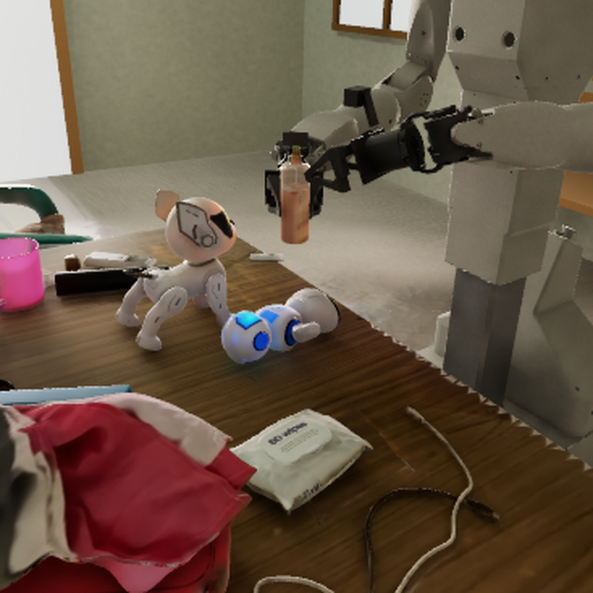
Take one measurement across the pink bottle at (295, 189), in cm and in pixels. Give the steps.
Real size ≈ 14.2 cm
Opposite edges: (295, 157), (295, 243)
Size in pixels = 243 − 157 = 86 px
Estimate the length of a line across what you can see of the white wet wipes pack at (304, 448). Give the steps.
Real size ≈ 12.6 cm
Opposite edges: (250, 488), (340, 423)
Size in pixels = √((340 − 250)² + (488 − 423)²) = 111 px
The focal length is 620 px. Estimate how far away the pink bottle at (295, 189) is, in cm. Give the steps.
Distance = focal length × real size / size in pixels = 620 × 14.2 / 86 = 102.4 cm
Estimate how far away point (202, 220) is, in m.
0.860
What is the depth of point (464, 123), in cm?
80.8
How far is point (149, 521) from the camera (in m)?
0.434
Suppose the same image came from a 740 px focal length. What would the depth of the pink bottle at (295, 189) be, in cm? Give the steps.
Distance = focal length × real size / size in pixels = 740 × 14.2 / 86 = 122.2 cm
